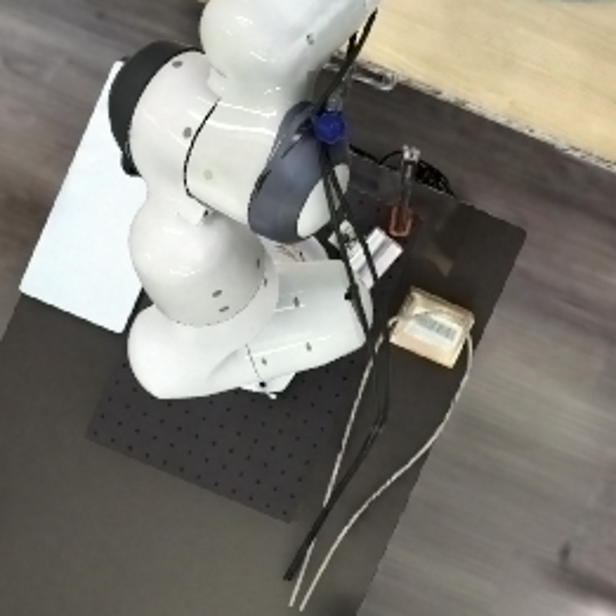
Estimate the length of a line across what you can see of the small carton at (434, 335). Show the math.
Actual size ≈ 9.1 cm
Edges: (399, 320), (462, 347)
Apparent size = √((462 - 399)² + (347 - 320)²) = 69 px
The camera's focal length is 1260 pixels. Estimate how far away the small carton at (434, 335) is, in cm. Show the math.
Depth = focal length × actual size / apparent size = 1260 × 9.1 / 69 = 166.2 cm
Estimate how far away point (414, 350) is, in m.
1.669
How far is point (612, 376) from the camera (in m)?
2.465
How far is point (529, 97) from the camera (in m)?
1.567
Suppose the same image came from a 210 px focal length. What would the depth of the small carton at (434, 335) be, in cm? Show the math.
Depth = focal length × actual size / apparent size = 210 × 9.1 / 69 = 27.7 cm
